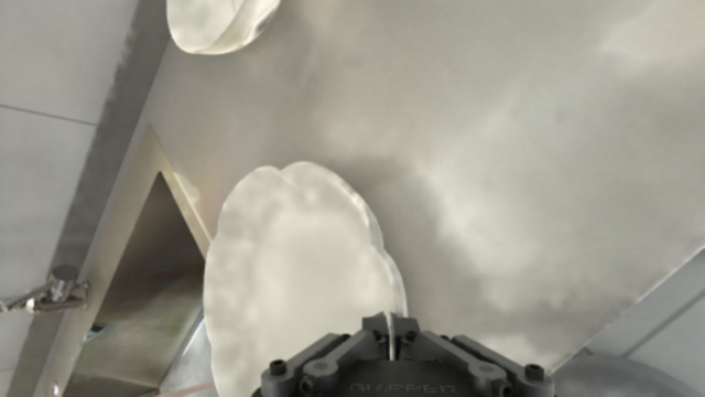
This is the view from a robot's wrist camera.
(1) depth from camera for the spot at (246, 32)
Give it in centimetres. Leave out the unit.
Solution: 33.9
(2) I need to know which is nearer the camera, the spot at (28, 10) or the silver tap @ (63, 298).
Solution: spot at (28, 10)
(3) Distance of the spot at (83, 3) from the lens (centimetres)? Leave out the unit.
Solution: 44.9
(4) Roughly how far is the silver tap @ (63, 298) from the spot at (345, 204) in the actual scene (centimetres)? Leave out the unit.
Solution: 60.8
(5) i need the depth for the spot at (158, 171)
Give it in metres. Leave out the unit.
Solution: 0.507
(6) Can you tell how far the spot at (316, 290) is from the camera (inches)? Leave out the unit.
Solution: 11.2
